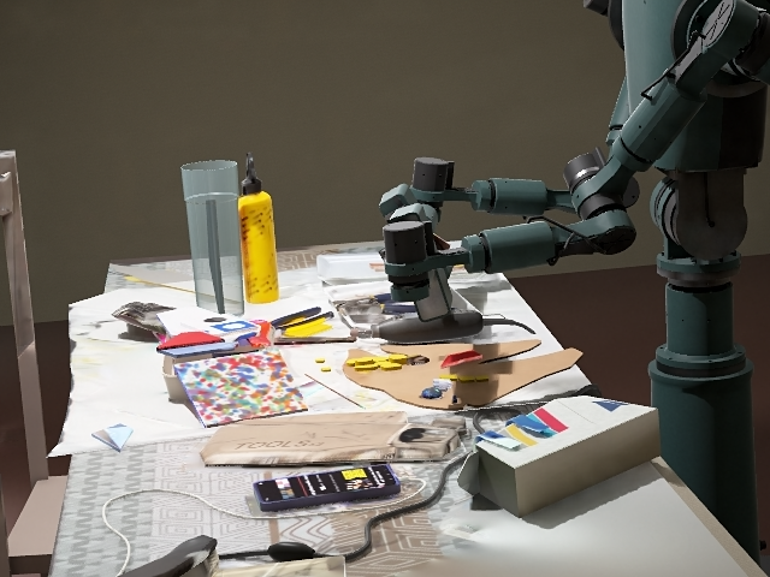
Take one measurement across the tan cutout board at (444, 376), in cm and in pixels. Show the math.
Physical size ≈ 29.3 cm
Opposite edges: (350, 380), (560, 372)
Size in pixels = sqrt((560 - 350)^2 + (380 - 372)^2) = 210 px
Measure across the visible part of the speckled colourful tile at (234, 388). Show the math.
Physical size ≈ 14.7 cm
Opposite edges: (188, 396), (293, 379)
Size in pixels = sqrt((293 - 188)^2 + (396 - 379)^2) = 106 px
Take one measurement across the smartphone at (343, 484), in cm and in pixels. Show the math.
Physical size ≈ 16.8 cm
Opposite edges: (255, 497), (396, 477)
Size in pixels = sqrt((396 - 255)^2 + (497 - 477)^2) = 142 px
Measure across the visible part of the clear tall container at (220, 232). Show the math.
Physical size ≈ 8.0 cm
Opposite edges: (190, 241), (240, 238)
Size in pixels = sqrt((240 - 190)^2 + (241 - 238)^2) = 50 px
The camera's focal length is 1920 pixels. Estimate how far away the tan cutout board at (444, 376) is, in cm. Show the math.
Depth = focal length * physical size / size in pixels = 1920 * 29.3 / 210 = 267.9 cm
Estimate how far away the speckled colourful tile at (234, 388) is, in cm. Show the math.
Depth = focal length * physical size / size in pixels = 1920 * 14.7 / 106 = 266.3 cm
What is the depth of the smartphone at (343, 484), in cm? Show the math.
Depth = focal length * physical size / size in pixels = 1920 * 16.8 / 142 = 227.2 cm
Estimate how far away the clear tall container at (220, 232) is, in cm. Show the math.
Depth = focal length * physical size / size in pixels = 1920 * 8.0 / 50 = 307.2 cm
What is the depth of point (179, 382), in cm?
262.9
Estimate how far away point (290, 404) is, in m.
2.564
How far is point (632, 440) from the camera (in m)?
2.255
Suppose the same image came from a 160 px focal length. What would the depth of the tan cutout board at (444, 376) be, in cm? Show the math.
Depth = focal length * physical size / size in pixels = 160 * 29.3 / 210 = 22.3 cm
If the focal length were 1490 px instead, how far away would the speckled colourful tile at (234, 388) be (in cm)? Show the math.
Depth = focal length * physical size / size in pixels = 1490 * 14.7 / 106 = 206.6 cm
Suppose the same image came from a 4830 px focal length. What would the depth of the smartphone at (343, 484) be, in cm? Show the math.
Depth = focal length * physical size / size in pixels = 4830 * 16.8 / 142 = 571.4 cm
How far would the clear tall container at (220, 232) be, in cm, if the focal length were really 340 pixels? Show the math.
Depth = focal length * physical size / size in pixels = 340 * 8.0 / 50 = 54.4 cm
